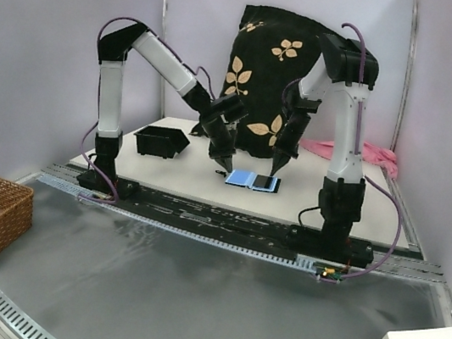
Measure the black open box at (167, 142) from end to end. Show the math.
Physical size ≈ 18.8 cm
Edge pixels: (136, 139), (187, 145)
Apparent size = √((187 − 136)² + (145 − 139)²) = 51 px
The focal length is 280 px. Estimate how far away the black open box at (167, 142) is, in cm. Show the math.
Depth = focal length × physical size ÷ apparent size = 280 × 18.8 ÷ 51 = 103.2 cm
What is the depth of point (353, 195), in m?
0.500
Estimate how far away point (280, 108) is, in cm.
102.9
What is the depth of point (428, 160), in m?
0.714
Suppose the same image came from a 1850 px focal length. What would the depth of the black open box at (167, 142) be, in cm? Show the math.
Depth = focal length × physical size ÷ apparent size = 1850 × 18.8 ÷ 51 = 682.0 cm
